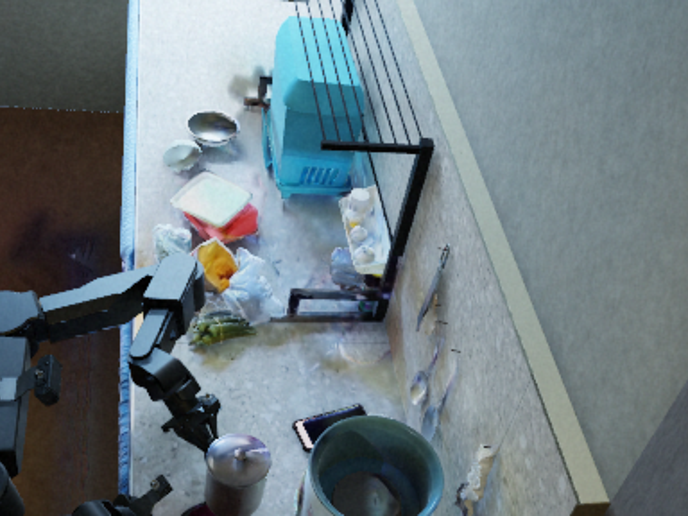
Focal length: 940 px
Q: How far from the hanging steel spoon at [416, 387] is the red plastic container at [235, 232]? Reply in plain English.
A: ~0.68 m
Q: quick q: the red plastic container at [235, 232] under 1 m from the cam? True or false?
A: false
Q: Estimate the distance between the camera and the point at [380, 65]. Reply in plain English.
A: The depth is 2.41 m.
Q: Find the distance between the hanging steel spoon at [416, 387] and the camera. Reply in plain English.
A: About 2.00 m.
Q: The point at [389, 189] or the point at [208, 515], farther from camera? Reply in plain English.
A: Farther: the point at [389, 189]
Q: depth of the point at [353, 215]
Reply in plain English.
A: Approximately 2.33 m.
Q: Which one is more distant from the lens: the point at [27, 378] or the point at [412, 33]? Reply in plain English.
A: The point at [412, 33], I'd say.
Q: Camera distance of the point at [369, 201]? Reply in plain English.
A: Estimated at 2.39 m.
